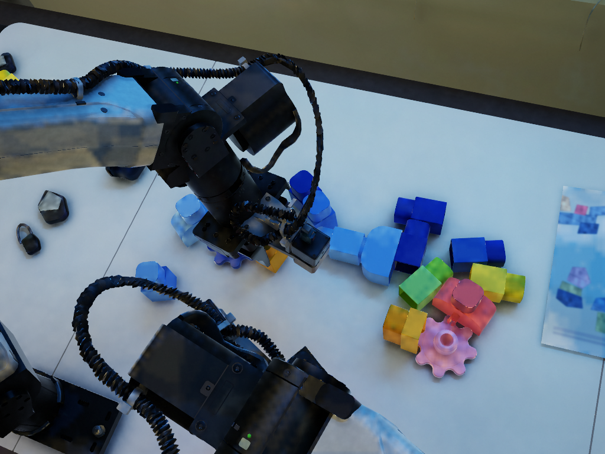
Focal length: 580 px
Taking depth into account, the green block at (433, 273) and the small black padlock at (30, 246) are 528 millimeters apart.
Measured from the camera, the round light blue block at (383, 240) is 682 millimeters away.
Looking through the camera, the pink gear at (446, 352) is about 619 millimeters away.
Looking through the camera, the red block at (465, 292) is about 613 millimeters away.
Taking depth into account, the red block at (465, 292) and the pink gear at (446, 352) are 68 millimeters apart.
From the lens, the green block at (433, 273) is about 657 millimeters away.
